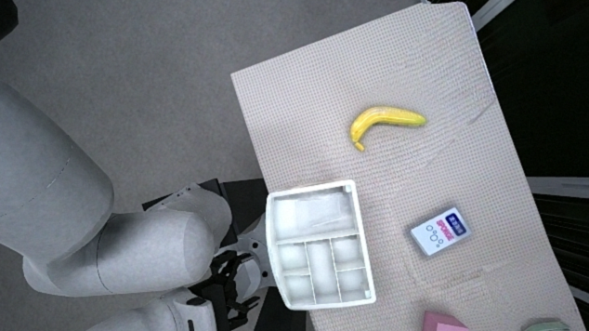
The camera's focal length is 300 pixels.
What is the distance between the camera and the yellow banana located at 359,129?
72.0 cm
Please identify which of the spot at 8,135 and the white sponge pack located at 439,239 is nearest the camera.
the spot at 8,135
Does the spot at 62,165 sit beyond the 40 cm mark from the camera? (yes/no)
no
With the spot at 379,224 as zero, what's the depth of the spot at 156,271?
-37.7 cm
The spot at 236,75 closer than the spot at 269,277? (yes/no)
yes
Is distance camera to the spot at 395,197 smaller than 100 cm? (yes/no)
yes
